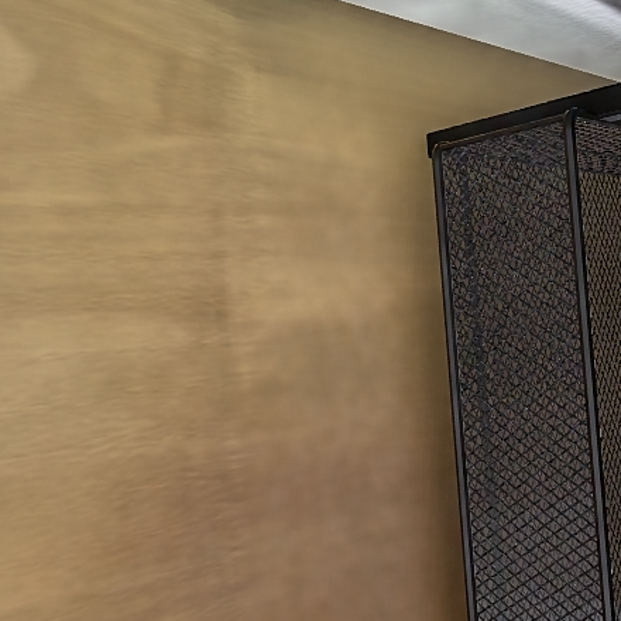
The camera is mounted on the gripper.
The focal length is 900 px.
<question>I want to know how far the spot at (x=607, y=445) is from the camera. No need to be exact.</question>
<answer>14 inches.</answer>
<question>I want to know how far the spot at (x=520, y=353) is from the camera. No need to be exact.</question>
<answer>11 inches.</answer>
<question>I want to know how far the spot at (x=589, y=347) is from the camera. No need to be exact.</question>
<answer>10 inches.</answer>
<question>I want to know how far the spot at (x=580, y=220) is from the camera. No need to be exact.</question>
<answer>10 inches.</answer>
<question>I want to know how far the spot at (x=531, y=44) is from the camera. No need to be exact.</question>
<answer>13 inches.</answer>
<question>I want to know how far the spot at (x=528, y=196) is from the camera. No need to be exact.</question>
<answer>11 inches.</answer>
